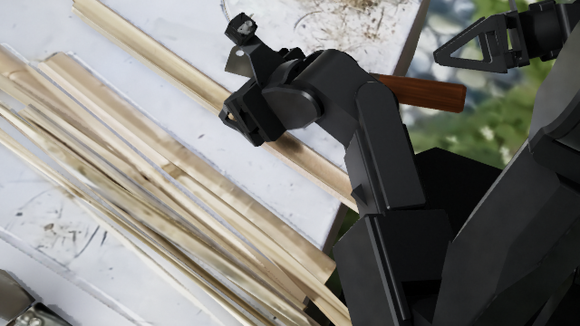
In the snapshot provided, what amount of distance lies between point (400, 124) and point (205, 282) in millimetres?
285

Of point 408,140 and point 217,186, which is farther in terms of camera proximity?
point 217,186

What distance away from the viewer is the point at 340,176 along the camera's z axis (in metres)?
1.379

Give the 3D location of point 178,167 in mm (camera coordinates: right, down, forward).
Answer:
(-131, 5, 1370)

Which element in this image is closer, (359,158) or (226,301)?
(359,158)

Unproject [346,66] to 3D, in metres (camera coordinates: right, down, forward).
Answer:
(0.060, -0.103, 1.238)

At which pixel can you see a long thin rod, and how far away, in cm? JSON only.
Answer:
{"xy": [120, 195], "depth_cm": 133.0}

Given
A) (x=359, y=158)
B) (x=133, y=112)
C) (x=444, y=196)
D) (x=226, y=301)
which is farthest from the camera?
(x=444, y=196)

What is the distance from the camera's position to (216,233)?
1327 mm

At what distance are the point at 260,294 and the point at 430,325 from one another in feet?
0.858

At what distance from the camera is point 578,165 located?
892 mm

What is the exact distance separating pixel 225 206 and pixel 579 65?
0.576 meters

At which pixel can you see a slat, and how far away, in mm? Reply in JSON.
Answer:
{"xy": [259, 238], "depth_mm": 1321}

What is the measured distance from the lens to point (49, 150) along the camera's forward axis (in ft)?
4.455

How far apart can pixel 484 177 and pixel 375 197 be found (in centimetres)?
72.8

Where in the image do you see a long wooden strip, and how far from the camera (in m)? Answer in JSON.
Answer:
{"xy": [182, 77], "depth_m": 1.441}

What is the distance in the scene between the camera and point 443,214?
1.163 metres

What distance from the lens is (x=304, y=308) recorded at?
4.210 feet

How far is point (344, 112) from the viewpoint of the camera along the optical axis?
121.3 centimetres

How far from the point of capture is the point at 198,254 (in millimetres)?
1292
